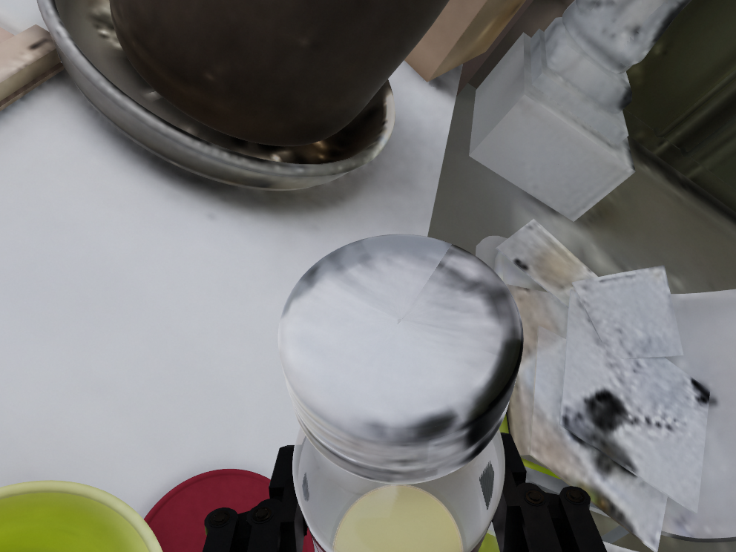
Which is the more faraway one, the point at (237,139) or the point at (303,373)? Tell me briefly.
The point at (237,139) is deeper.

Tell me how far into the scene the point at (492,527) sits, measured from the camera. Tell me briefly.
The depth is 68.5 cm.

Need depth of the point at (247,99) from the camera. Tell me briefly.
Its depth is about 37.4 cm.

